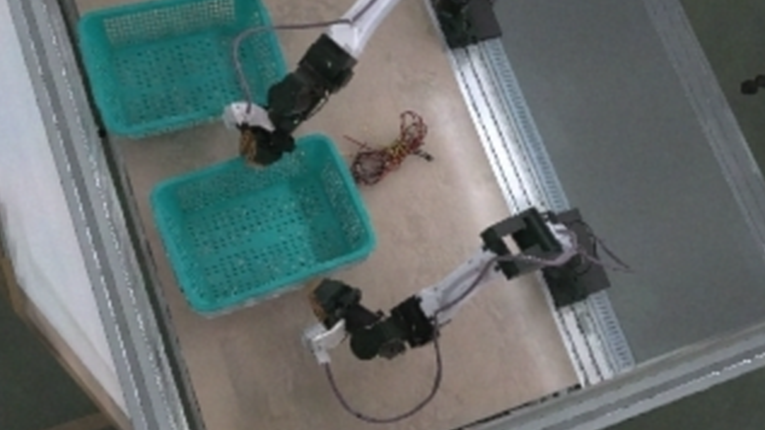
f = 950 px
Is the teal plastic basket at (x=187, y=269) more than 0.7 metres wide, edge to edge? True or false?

false

